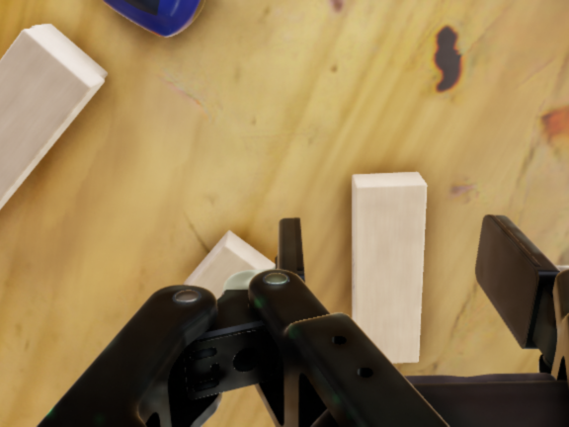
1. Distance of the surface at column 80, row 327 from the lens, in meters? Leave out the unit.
0.238
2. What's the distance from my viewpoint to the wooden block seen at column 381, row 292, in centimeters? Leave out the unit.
21.5
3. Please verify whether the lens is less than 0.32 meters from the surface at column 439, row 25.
yes
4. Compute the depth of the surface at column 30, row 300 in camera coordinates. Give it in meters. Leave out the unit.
0.234
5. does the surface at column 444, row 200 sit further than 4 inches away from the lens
yes
